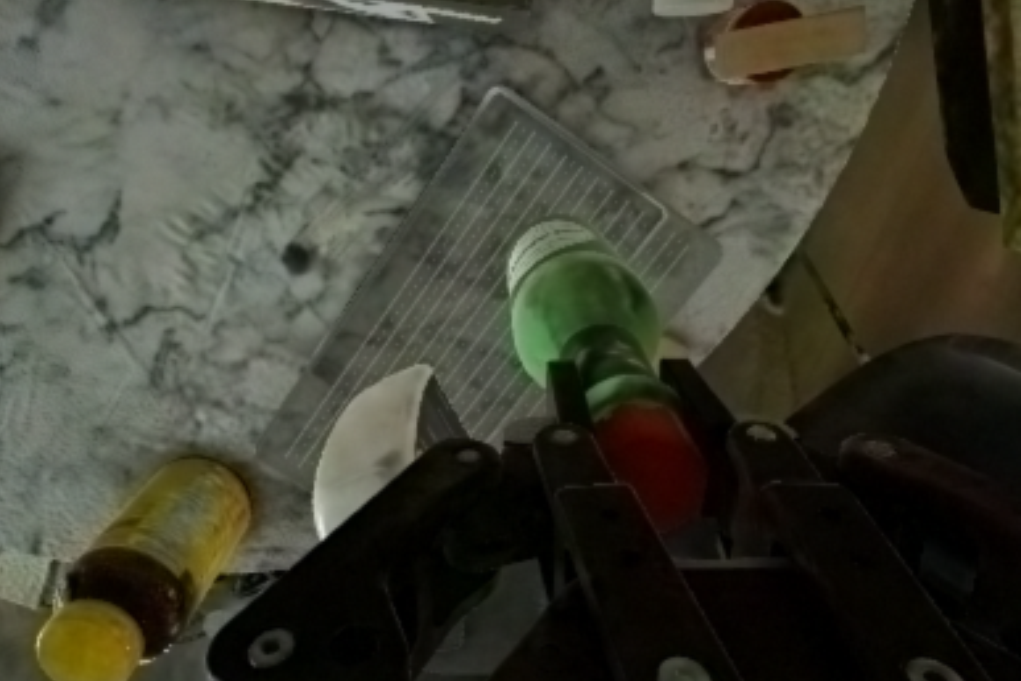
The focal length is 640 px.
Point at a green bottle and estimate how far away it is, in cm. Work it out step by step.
Location: (560, 262)
Edges: (517, 345), (656, 308)
Apparent size = √((656 − 517)² + (345 − 308)²) = 144 px
Real size ≈ 4.5 cm
Depth = focal length × real size ÷ apparent size = 640 × 4.5 ÷ 144 = 20.0 cm
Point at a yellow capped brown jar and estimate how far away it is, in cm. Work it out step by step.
Location: (172, 558)
Edges: (110, 520), (213, 583)
Apparent size = √((213 − 110)² + (583 − 520)²) = 121 px
Real size ≈ 7.9 cm
Depth = focal length × real size ÷ apparent size = 640 × 7.9 ÷ 121 = 41.8 cm
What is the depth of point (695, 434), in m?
0.136
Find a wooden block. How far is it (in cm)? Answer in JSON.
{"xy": [808, 30], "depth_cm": 34.4}
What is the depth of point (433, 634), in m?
0.105
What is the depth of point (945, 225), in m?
1.173
